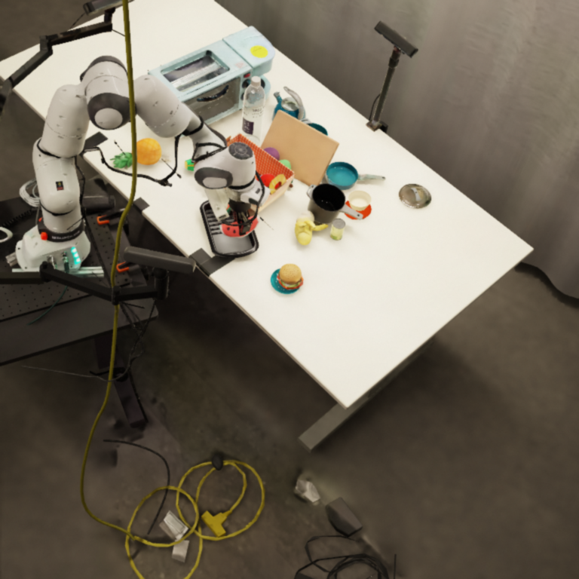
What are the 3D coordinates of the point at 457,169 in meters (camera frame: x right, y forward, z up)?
(0.718, 3.670, 0.515)

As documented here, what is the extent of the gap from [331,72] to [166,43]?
838mm

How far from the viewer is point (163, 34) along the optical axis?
334.4cm

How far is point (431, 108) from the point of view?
3.520 m

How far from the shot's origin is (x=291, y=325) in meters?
2.616

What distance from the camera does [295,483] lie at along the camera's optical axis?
313.4cm

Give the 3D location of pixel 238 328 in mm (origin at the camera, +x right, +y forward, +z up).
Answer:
(-208, 3499, -158)

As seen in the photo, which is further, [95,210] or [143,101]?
[95,210]

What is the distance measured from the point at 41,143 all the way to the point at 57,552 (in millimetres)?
1419

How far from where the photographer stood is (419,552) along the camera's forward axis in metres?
3.030

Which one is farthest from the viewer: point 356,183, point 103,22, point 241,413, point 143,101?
point 241,413

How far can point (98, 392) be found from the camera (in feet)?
10.720

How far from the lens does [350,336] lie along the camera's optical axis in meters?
2.614

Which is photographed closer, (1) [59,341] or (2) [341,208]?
(1) [59,341]

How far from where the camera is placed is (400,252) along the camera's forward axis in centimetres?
282.5

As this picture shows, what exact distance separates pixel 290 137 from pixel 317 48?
97.2 cm

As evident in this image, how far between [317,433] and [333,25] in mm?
1724
